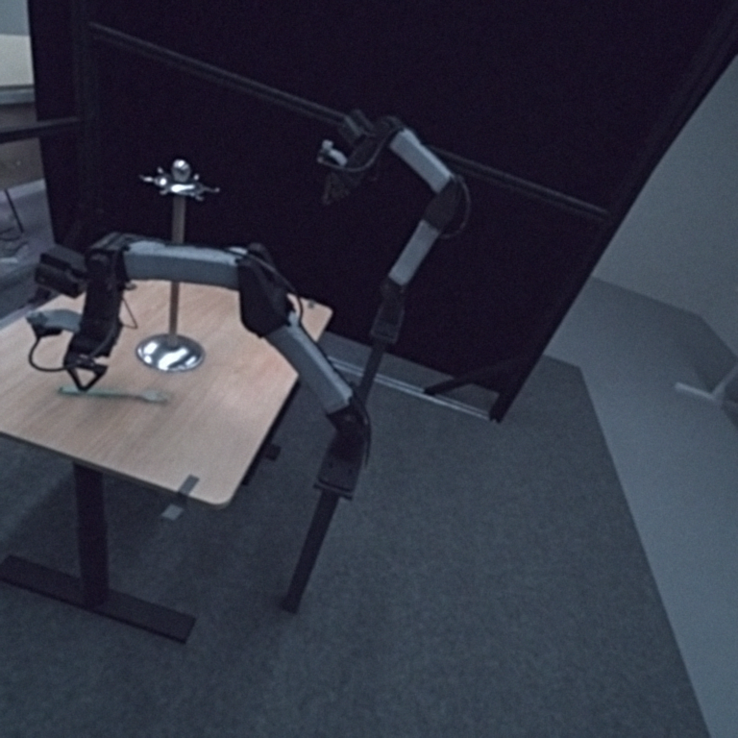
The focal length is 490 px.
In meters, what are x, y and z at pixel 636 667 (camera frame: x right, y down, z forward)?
(0.832, 0.927, 1.514)

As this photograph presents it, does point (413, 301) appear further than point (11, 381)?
Yes

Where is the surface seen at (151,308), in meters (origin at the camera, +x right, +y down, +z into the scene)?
(-0.549, -0.152, 1.229)

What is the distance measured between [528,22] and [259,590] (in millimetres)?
2022

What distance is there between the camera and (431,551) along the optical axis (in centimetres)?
163.8

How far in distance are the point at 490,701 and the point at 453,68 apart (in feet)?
6.840

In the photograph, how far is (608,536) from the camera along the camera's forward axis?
194.4 cm

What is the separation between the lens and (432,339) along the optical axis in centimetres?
246.2

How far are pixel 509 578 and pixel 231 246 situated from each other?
1.856 meters

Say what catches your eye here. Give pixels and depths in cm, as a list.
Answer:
- silver metal kitchenware (155, 347): 108.8 cm

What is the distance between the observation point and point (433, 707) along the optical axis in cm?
125.1

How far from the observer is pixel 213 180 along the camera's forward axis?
224.2 cm

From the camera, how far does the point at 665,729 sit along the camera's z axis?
1.383 m

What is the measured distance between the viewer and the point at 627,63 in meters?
1.676

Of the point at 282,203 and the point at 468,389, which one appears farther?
the point at 468,389

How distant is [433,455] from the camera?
6.653 ft

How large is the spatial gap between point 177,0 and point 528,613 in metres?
2.619

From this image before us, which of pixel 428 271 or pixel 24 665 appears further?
pixel 428 271
